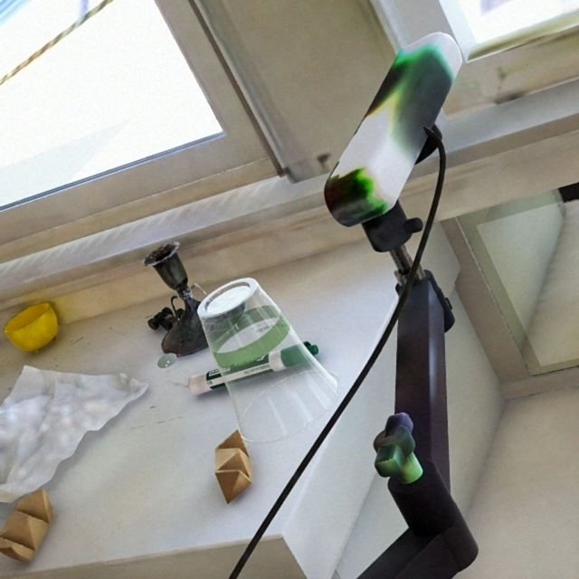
### Let me know how far beyond the light brown wooden block at <26, 541> the white crumpled sheet at <70, 406> sits along the viewing direction. Reply in plain English.
by 0.21 m

### Between the marker at <214, 377> and the yellow bowl at <22, 332>, which is at greater depth? Reply in plain English.
Looks like the yellow bowl.

### Compute the depth of the dark metal holder at <184, 343> in camera coordinates. Reply in plain English.
Around 1.27 m.

### Report the depth value at the surface at <257, 275>. Reply in plain English.
It's roughly 1.35 m from the lens.

### closer to camera: the surface at <433, 483> or the surface at <476, 422>? Reply in plain English.
The surface at <433, 483> is closer to the camera.

### How far away does the surface at <417, 429> sit from the point where this was shot? Reply in plain English.
I'd say 0.65 m.

